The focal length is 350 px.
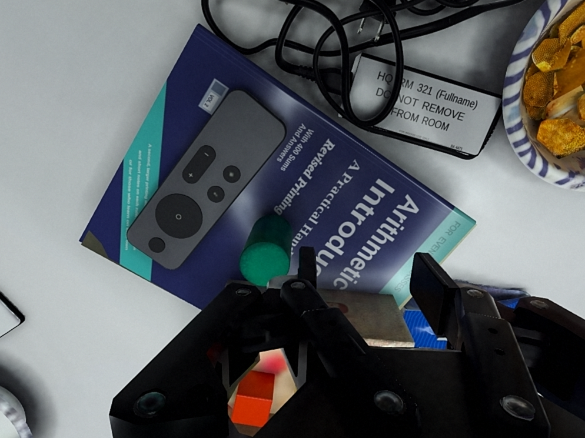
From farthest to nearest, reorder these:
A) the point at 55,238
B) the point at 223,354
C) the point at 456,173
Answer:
1. the point at 55,238
2. the point at 456,173
3. the point at 223,354

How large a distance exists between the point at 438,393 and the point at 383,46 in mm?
250

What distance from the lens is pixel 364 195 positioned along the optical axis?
9.85 inches

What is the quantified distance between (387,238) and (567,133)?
0.16 m

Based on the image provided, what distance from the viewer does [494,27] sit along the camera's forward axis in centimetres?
25.5

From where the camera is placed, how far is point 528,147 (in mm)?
245

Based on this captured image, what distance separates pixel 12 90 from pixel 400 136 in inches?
11.94

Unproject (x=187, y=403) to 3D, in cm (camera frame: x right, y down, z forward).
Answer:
(-2.2, 3.8, 7.2)

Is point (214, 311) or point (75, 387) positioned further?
point (75, 387)

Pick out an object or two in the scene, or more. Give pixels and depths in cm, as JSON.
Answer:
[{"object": "green cylinder", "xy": [271, 262], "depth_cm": 20.8}, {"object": "dark grey remote", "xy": [249, 123], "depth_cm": 22.8}]

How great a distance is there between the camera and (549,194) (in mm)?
294

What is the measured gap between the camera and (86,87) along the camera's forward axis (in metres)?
0.27

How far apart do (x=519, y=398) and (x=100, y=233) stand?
0.28 metres

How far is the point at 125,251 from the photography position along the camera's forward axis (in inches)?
10.63

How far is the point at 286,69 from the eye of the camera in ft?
0.81

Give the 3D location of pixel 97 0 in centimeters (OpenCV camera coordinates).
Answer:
(-14.2, -16.0, 25.5)

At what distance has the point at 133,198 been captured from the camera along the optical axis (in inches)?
10.07

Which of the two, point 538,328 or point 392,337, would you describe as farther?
point 392,337
